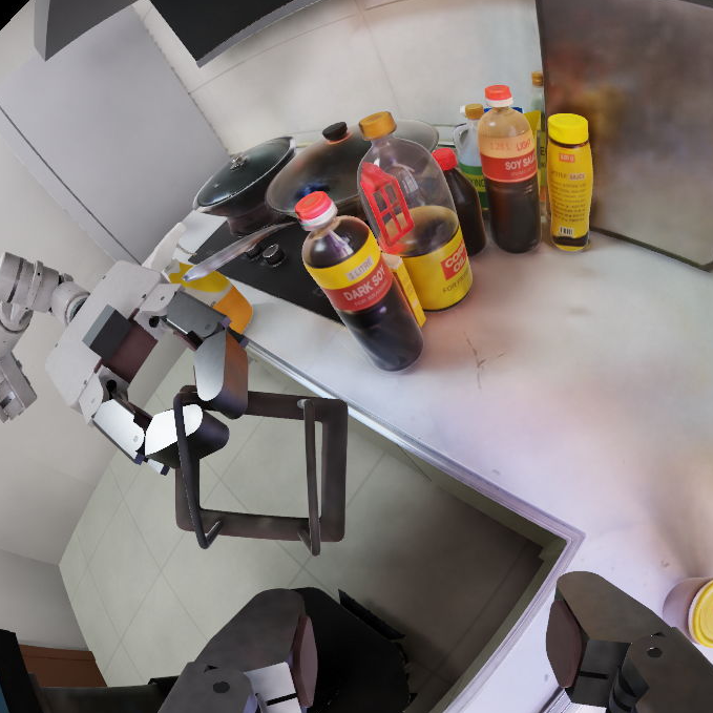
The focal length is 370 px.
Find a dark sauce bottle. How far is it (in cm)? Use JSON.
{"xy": [363, 269], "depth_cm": 34.8}
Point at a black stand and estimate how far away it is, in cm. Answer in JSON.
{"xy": [303, 530], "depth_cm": 27.0}
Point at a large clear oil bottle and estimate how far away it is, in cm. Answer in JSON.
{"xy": [437, 251], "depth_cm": 43.2}
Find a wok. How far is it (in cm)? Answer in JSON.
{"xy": [198, 269], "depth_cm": 43.0}
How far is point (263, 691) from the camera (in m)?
0.077
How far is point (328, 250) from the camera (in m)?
0.327
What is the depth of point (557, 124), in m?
0.347
